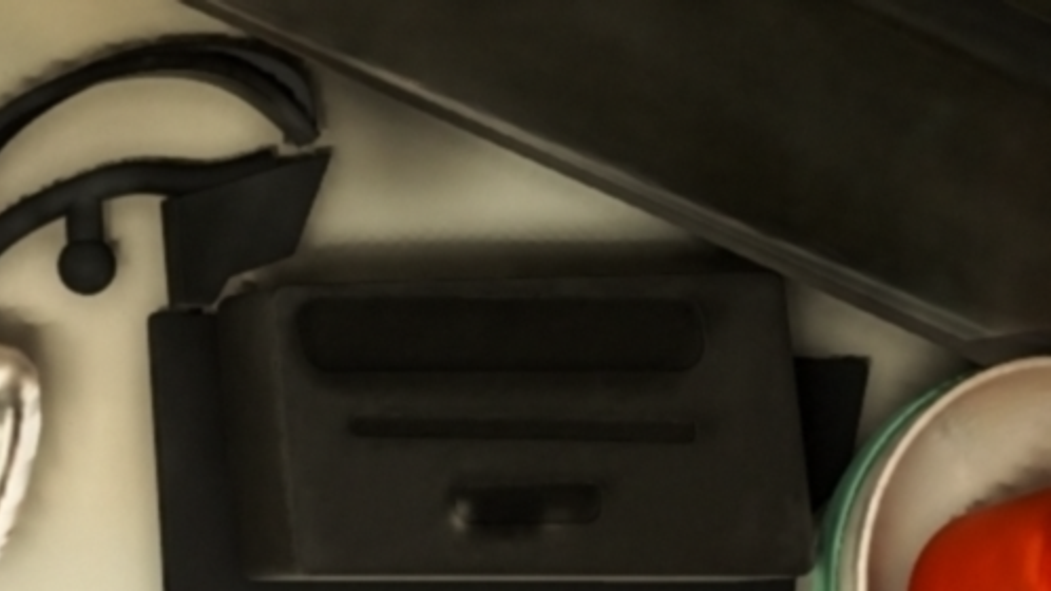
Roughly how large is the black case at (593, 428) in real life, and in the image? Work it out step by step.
Physical size ~ 18.8 cm
Endpoints: (228, 439), (801, 423)
Apparent size = sqrt((801 - 228)**2 + (439 - 423)**2) = 573 px
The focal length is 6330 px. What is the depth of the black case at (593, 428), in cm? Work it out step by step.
Depth = focal length * physical size / apparent size = 6330 * 18.8 / 573 = 207.7 cm
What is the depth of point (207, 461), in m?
2.030
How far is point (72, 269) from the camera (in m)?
2.008
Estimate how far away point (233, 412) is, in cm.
202.6
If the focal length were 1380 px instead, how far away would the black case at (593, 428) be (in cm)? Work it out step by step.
Depth = focal length * physical size / apparent size = 1380 * 18.8 / 573 = 45.3 cm
